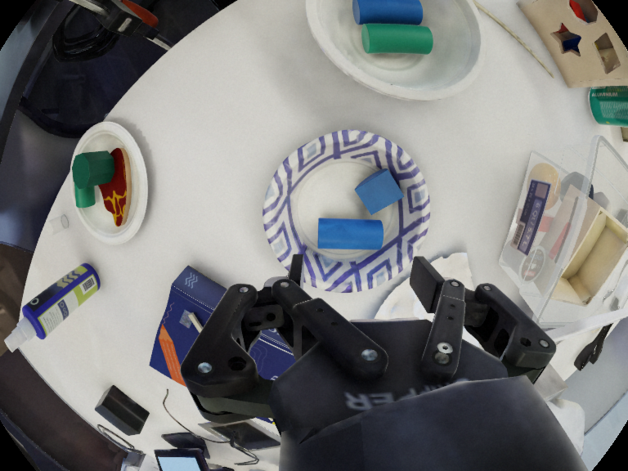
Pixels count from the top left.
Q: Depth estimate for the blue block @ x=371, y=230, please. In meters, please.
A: 0.224 m
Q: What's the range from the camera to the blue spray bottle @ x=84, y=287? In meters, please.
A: 0.249 m
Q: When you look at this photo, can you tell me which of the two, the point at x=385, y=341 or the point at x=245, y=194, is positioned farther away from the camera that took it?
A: The point at x=245, y=194
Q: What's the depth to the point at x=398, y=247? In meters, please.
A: 0.234 m
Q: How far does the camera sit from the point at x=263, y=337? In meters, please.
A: 0.251 m
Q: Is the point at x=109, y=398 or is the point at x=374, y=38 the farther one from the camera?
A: The point at x=109, y=398
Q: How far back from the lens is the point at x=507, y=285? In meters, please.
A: 0.280 m
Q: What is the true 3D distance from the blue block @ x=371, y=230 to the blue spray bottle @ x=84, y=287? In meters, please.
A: 0.391 m
